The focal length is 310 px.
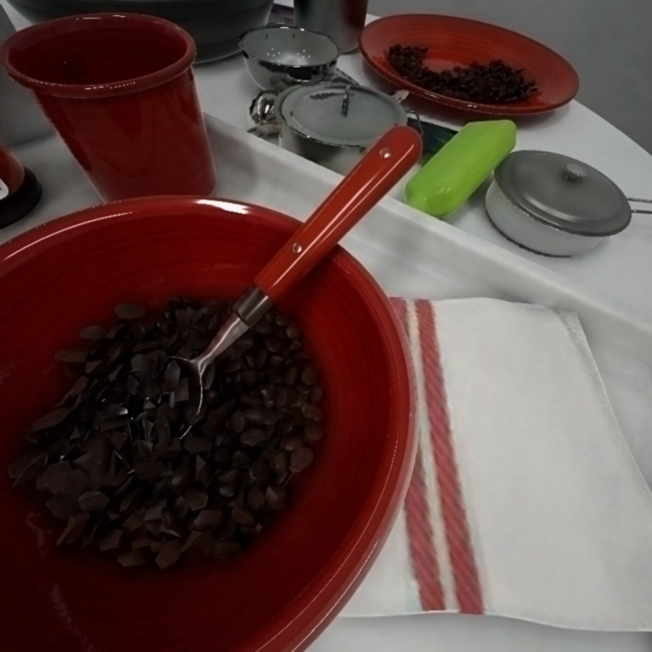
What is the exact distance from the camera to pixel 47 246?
4.70 inches

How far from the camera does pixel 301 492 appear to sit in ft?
0.398

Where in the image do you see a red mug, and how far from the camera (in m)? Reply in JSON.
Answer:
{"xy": [115, 99], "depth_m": 0.145}

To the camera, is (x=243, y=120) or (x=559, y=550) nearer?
(x=559, y=550)

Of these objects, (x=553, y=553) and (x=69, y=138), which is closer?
(x=553, y=553)

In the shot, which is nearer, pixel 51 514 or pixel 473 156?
pixel 51 514

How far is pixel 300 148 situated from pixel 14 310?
0.198 m

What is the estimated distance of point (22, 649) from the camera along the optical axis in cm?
7.2

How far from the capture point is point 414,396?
97 millimetres

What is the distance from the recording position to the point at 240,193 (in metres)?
0.230

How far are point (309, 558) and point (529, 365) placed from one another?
13.7cm

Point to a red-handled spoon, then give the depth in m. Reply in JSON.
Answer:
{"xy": [308, 238], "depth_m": 0.120}

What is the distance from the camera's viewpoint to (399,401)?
0.321 feet

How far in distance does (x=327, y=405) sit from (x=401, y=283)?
9.9cm

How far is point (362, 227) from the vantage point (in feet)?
0.693

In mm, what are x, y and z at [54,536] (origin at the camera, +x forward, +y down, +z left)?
(104, 72, 93)

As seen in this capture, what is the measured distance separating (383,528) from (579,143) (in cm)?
43.2

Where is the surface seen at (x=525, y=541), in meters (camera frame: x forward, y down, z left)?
(0.117, 0.083, -0.077)

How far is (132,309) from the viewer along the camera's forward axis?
0.470 ft
